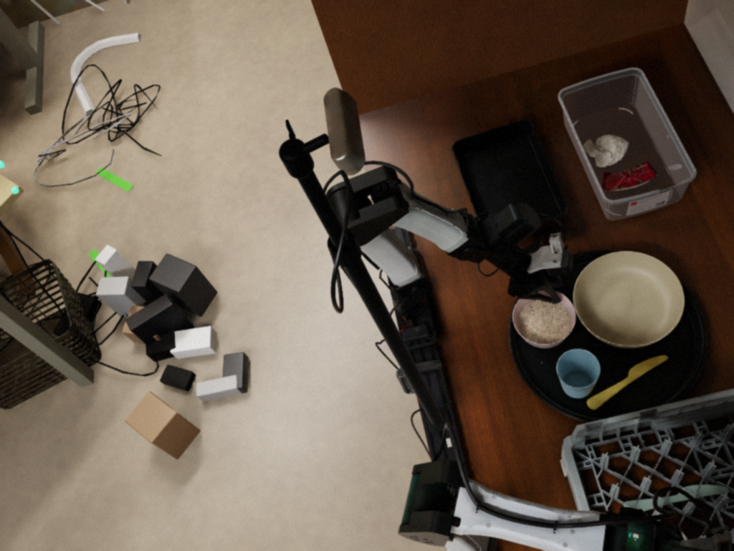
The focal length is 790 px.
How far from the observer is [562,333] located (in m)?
1.526

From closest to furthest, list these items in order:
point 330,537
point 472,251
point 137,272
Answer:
point 472,251
point 330,537
point 137,272

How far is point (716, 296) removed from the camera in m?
1.522

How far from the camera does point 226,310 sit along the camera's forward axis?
261.5cm

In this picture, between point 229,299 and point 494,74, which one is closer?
point 494,74

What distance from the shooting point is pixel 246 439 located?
238.5cm

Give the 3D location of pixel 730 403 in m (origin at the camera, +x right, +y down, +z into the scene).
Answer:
(0.629, 0.222, 1.367)

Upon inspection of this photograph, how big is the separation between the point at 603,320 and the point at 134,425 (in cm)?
139.8

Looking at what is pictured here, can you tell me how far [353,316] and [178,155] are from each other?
1.008m

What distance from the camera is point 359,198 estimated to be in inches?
50.48

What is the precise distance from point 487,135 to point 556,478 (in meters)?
0.765

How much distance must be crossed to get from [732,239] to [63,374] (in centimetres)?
203.7

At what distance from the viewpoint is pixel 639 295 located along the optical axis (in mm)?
1546

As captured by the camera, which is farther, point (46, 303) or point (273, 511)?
point (46, 303)

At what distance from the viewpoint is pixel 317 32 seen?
3.134 metres

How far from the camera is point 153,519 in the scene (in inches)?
91.63

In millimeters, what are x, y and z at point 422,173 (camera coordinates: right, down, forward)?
(127, -233, 1801)
